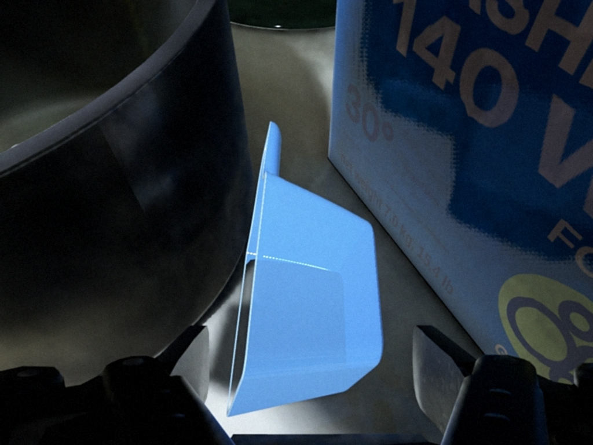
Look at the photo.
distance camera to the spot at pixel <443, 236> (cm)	16.4
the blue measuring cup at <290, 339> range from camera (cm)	12.4
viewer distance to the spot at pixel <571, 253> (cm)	11.1
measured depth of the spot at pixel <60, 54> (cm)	23.8
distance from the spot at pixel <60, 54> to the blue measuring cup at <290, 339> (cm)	21.6
